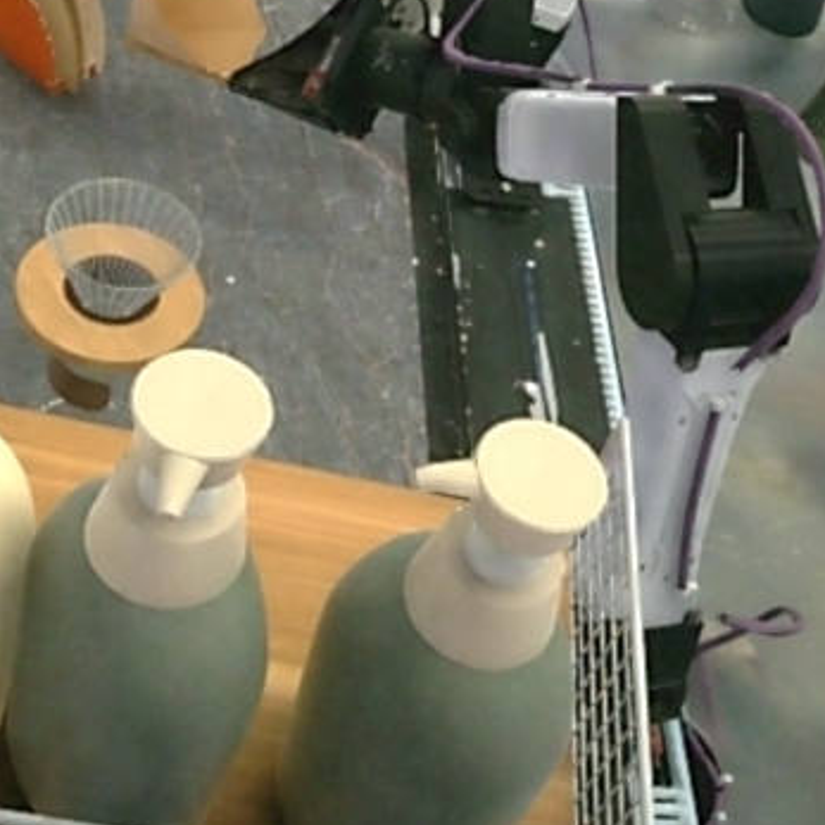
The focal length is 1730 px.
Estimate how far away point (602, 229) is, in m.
1.498
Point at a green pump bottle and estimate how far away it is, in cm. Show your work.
Pixel: (136, 702)
Opposite edges: (23, 575), (263, 602)
Size in the image = sqrt((263 - 23)^2 + (602 - 575)^2) = 242 px
Physical size: about 7.4 cm
Depth = focal length * physical size / size in the image = 1730 * 7.4 / 242 = 52.9 cm
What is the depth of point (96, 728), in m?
0.501
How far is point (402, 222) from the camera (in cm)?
144.5
